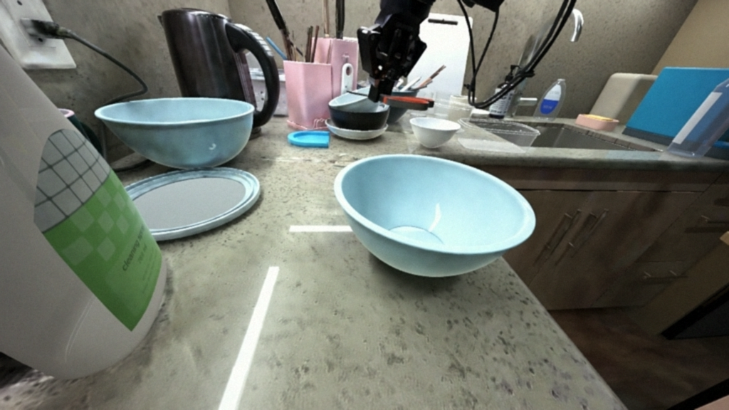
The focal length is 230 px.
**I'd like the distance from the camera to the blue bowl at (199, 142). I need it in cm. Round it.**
About 34 cm

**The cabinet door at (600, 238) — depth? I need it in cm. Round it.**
About 83 cm

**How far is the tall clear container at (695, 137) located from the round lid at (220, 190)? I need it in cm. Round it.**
About 125 cm

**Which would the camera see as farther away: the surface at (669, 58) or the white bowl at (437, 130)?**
The surface at (669, 58)

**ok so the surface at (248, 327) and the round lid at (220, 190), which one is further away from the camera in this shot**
The round lid at (220, 190)

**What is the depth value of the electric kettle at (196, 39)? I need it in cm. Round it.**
About 43 cm

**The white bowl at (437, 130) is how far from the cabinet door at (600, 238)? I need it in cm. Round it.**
About 81 cm

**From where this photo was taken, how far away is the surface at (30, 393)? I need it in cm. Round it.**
About 14 cm

